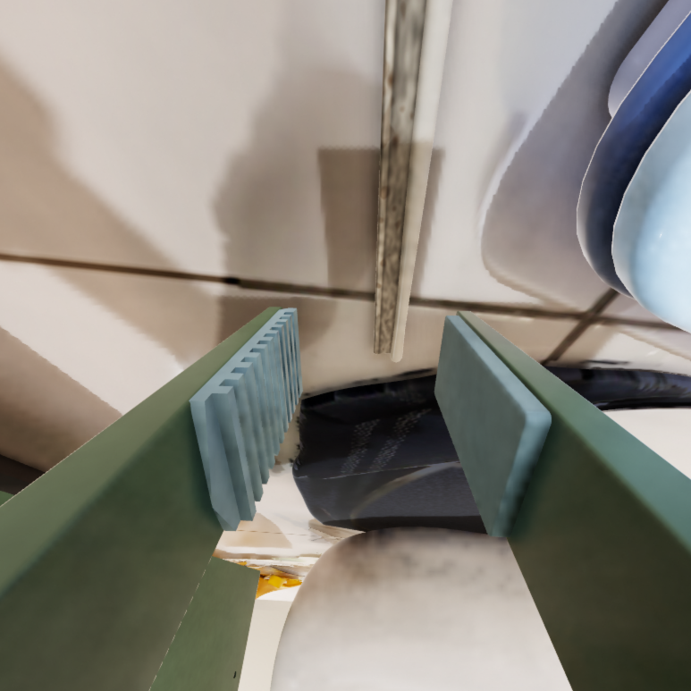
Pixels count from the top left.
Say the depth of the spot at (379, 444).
161 mm.
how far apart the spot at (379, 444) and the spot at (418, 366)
59 mm.
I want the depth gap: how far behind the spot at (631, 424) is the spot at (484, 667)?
27 mm.
